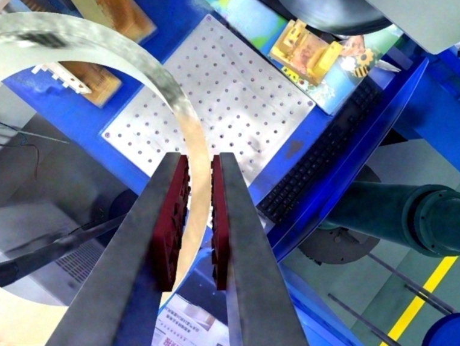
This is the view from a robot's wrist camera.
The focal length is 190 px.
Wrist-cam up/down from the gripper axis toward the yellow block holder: Up.
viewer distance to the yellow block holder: 0.353 m.
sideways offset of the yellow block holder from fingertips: Right: 0.187 m.
